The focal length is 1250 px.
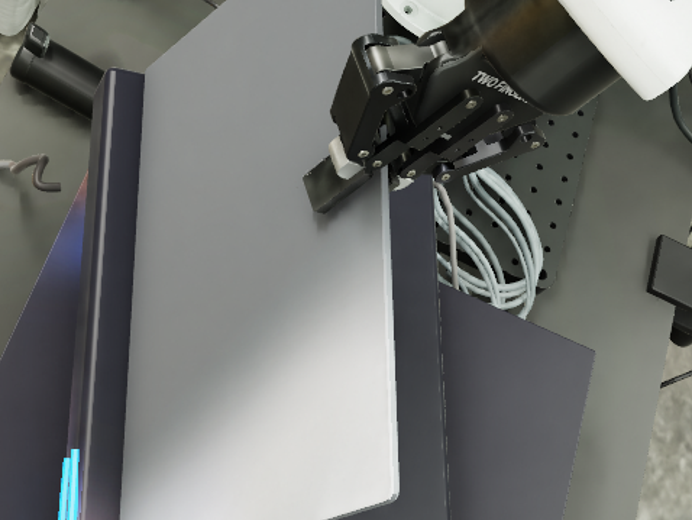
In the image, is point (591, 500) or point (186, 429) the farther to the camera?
point (591, 500)

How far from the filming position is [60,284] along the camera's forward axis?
2.703 feet

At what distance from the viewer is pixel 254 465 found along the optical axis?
0.623m

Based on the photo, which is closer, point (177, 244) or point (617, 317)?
point (177, 244)

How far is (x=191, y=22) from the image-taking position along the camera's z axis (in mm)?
1053

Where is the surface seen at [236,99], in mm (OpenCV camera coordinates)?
(-64, -94, 731)

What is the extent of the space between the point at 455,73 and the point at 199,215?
0.237 metres

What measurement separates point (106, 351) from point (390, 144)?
0.263 m

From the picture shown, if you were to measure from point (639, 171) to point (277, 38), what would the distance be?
0.550 meters

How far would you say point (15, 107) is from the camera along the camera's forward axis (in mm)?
966

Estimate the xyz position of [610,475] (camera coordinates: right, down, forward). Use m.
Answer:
(0.217, 0.177, 1.021)

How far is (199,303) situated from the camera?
0.707 metres

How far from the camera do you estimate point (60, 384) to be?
0.798 metres

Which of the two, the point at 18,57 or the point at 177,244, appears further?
the point at 18,57

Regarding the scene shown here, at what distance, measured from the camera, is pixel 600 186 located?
1138mm

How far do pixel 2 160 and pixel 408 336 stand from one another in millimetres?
341

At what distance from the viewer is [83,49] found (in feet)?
3.303

